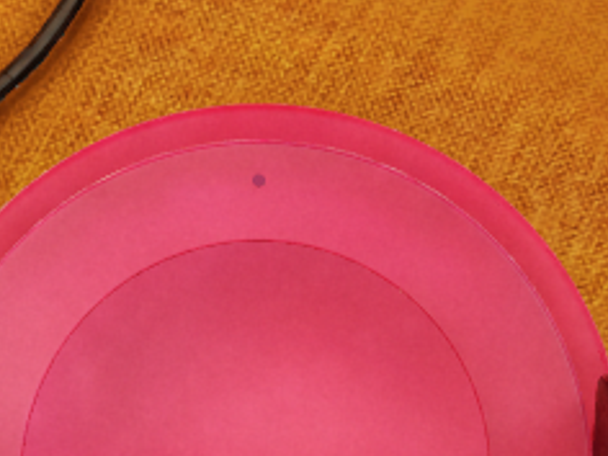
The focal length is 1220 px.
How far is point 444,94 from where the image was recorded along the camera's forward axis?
312mm

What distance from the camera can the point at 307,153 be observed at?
0.14m

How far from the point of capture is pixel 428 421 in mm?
142

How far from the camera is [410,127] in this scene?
0.31 meters

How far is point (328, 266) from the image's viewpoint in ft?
0.47

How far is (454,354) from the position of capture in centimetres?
14.2

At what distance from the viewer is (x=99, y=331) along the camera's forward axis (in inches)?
5.57

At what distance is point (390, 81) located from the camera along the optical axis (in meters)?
0.31

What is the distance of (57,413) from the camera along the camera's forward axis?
5.51 inches
